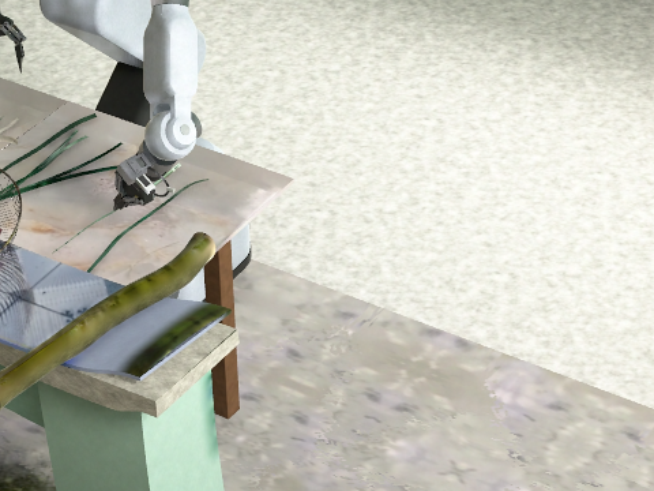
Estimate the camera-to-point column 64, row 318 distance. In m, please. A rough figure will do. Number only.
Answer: 3.4
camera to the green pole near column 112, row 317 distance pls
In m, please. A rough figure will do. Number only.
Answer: 3.4
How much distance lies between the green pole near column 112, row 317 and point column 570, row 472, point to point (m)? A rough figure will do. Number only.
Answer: 1.3
